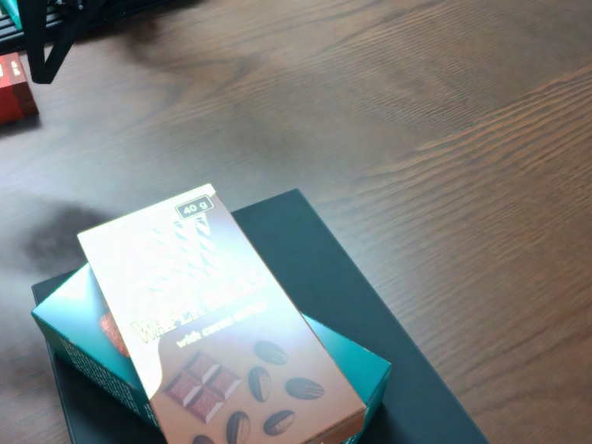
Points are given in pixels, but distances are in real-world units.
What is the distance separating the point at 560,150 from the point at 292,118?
25.7cm

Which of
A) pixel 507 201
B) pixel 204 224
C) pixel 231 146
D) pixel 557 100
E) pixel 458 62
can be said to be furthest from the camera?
pixel 458 62

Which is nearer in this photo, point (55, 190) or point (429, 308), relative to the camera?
point (429, 308)

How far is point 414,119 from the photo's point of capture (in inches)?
23.09

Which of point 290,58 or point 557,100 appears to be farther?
point 290,58

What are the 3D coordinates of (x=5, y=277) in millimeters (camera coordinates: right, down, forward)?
(-228, 44, 450)

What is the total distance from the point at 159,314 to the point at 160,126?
0.35 metres

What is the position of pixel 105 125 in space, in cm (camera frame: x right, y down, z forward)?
(-19.2, -9.7, 57.8)

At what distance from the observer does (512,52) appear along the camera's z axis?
671 mm

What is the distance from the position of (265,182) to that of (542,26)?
16.55 inches

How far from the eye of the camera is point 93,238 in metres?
0.29

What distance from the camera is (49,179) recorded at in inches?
20.66

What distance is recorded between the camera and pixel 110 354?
27.0 centimetres

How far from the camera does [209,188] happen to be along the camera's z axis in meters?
0.31

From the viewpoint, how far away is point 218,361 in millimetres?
243

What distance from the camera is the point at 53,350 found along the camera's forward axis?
12.24 inches

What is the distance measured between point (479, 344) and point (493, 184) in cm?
16.9
